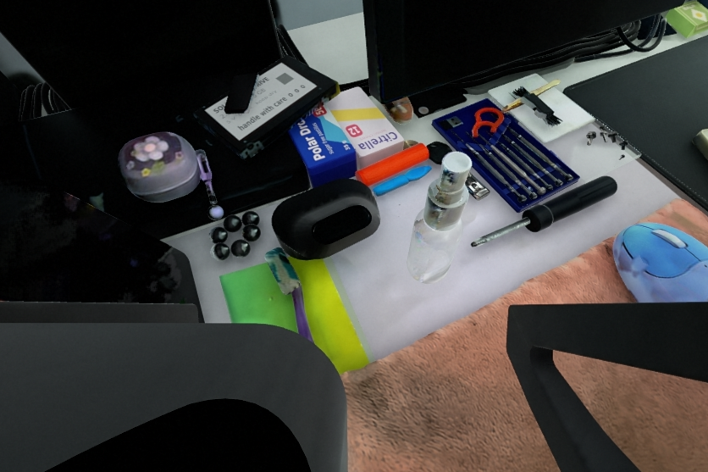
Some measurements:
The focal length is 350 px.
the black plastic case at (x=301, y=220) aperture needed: 75 mm.
